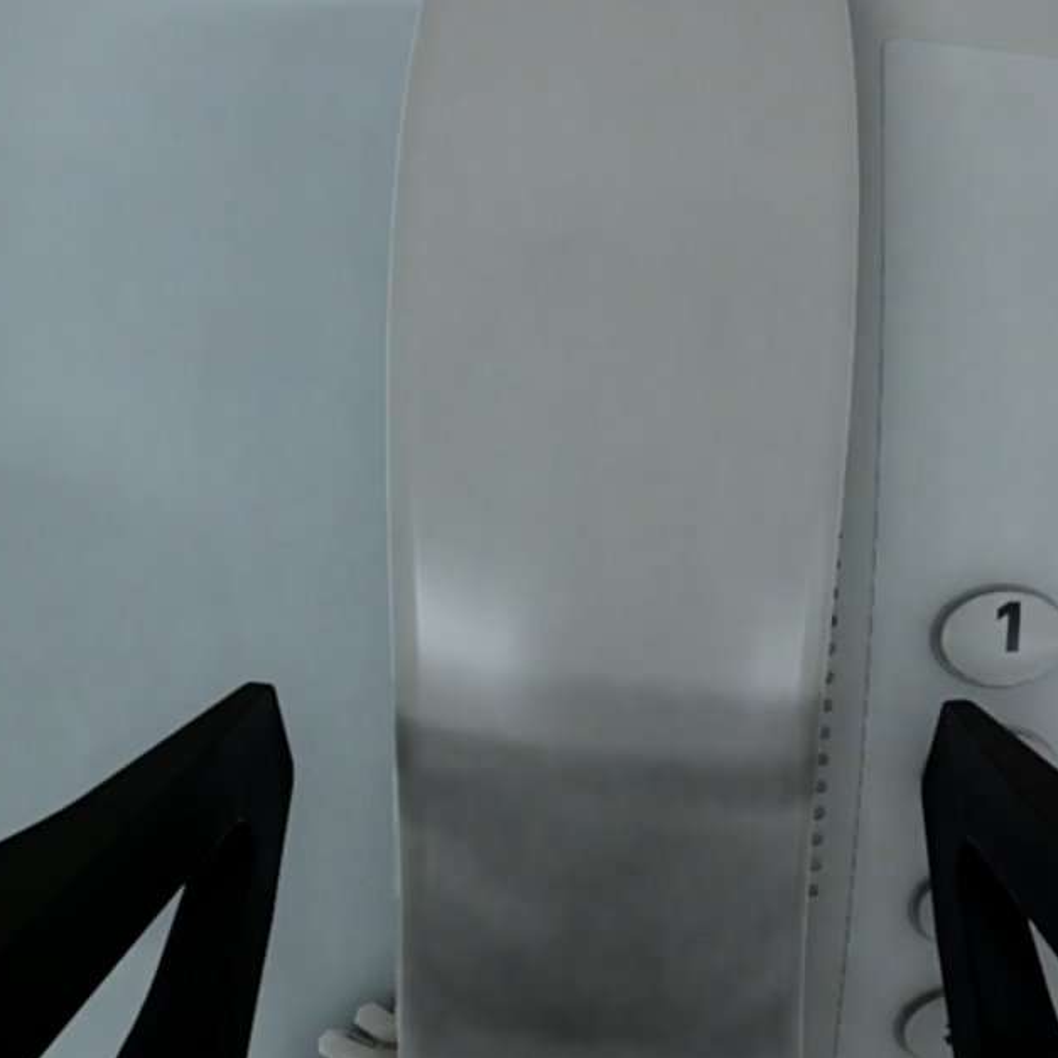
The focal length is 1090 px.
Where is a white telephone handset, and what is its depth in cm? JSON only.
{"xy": [586, 9], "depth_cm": 11.1}
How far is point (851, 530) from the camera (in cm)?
13.7
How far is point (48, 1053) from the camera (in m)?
0.149
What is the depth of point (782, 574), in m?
0.101
